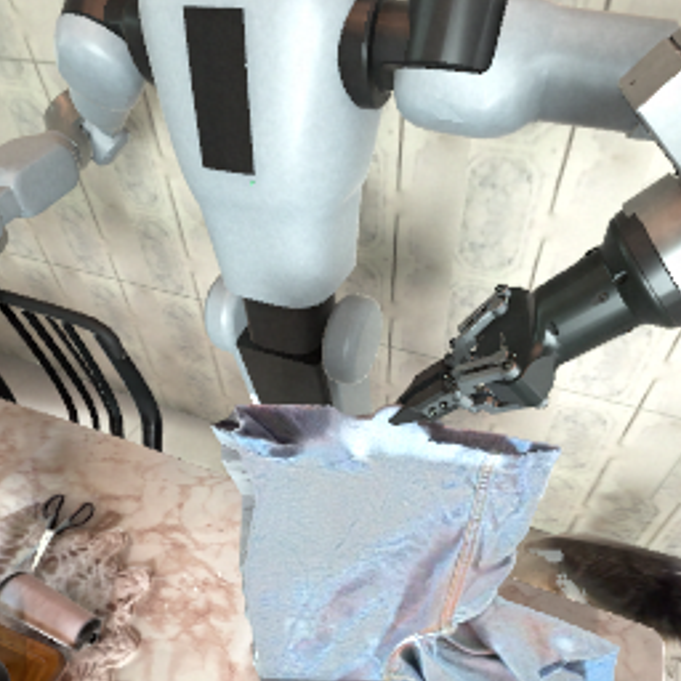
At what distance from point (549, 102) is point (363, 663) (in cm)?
59.5

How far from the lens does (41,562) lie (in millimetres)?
637

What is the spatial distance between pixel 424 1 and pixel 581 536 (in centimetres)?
136.9

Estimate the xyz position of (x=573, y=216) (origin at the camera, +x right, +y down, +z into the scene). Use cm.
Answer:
(43.7, -19.5, 100.1)

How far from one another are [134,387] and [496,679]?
2.189 feet

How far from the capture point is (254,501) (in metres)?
0.441

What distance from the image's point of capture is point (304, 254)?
2.251ft

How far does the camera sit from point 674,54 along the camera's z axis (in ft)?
0.741

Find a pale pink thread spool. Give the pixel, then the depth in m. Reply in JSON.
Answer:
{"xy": [17, 594], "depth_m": 0.553}

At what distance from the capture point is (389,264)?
1.222 metres

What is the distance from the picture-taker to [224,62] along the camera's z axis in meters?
0.583

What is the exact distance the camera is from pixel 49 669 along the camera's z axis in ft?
1.675

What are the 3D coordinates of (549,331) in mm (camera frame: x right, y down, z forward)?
(120, 4, 291)

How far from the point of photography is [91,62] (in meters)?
0.687

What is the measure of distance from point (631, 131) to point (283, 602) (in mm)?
577
